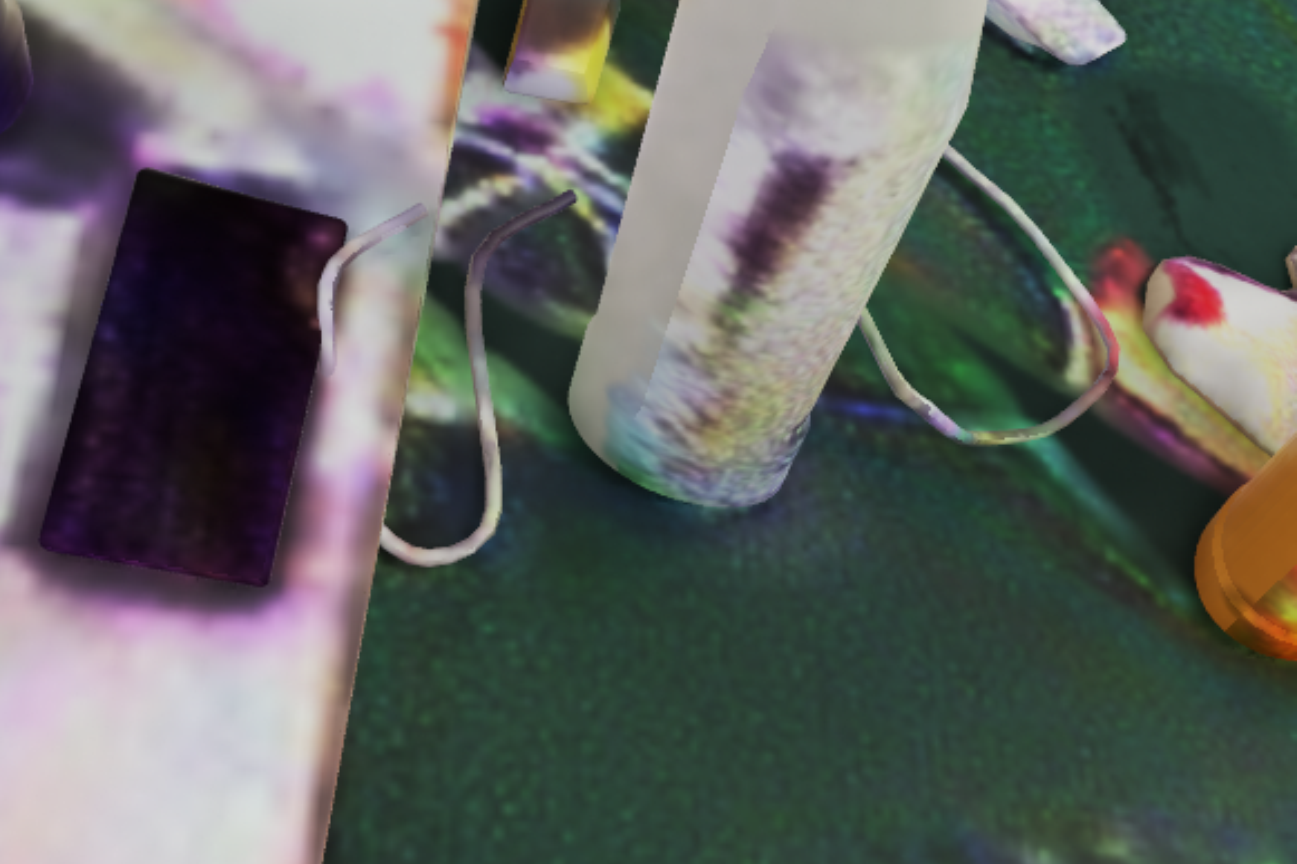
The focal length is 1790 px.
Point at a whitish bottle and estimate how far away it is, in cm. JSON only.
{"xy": [795, 72], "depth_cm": 43.8}
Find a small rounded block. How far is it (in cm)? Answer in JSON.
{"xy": [579, 21], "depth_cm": 70.9}
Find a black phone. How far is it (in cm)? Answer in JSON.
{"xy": [170, 347], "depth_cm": 58.2}
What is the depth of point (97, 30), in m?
0.648
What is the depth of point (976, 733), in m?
0.609
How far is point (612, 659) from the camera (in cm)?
60.2
